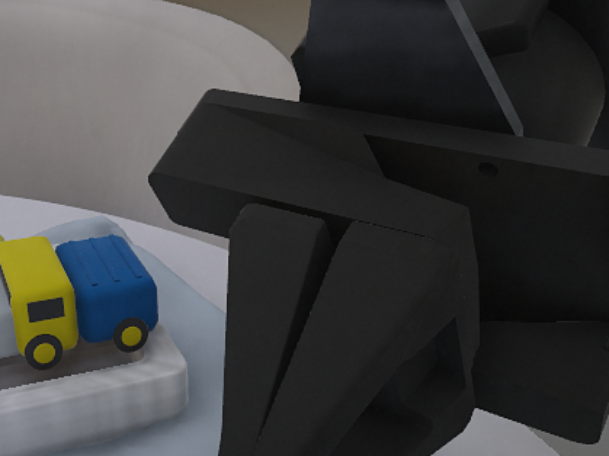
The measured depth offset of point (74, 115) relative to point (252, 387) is 0.864 m.
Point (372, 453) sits 0.169 m from the camera.
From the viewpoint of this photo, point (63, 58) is 1.026 m away.
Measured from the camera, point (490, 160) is 0.151 m away.
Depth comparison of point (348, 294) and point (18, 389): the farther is point (18, 389).
